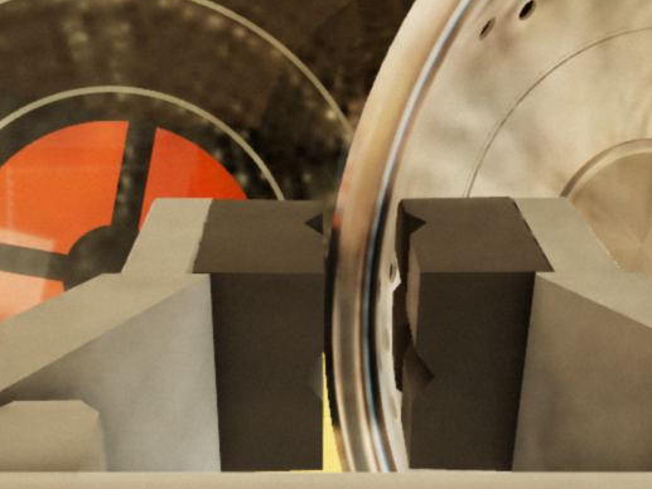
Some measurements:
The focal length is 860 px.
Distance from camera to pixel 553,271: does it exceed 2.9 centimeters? Yes
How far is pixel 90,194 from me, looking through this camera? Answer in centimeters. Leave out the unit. 13.9
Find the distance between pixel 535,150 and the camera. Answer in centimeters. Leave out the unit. 10.5
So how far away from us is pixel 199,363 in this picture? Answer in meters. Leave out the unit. 0.061
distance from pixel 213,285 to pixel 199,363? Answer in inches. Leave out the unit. 0.2
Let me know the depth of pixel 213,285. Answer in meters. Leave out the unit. 0.061
